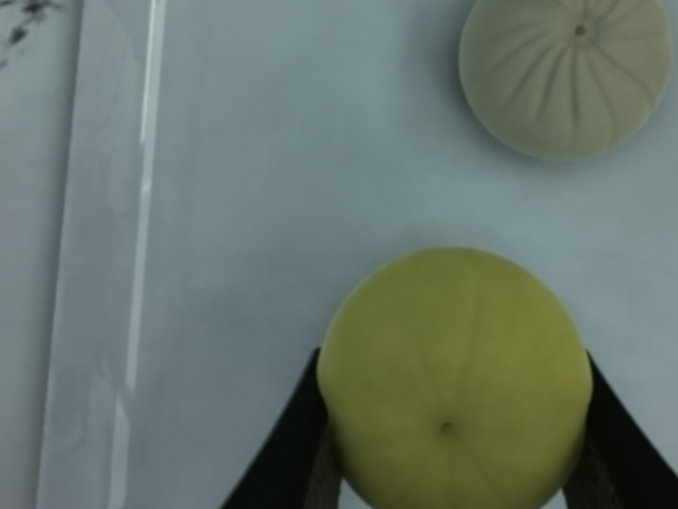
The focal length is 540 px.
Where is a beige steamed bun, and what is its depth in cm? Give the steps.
Pixel: (542, 67)
Opposite edges: (472, 9), (658, 102)
Span in the image = sqrt((658 - 472)^2 + (102 - 9)^2) = 208 px
Physical span: about 5.1 cm
Depth = focal length * physical span / span in the image = 540 * 5.1 / 208 = 13.2 cm
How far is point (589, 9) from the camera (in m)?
0.124
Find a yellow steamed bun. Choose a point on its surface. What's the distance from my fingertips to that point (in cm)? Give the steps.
Where the fingertips would meet: pixel (450, 377), depth: about 11.8 cm
Yellow steamed bun: pixel (422, 426), depth: about 8.8 cm
Ahead = object depth - fingertip depth = 8.8 - 11.8 = -3.0 cm
Right of the fingertips: about -0.6 cm
Down from the fingertips: about -0.3 cm
Distance = sqrt(ahead^2 + right^2 + down^2) = sqrt((-3.0)^2 + (-0.6)^2 + (-0.3)^2) = 3.1 cm
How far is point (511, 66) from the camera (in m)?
0.127
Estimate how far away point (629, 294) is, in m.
0.160
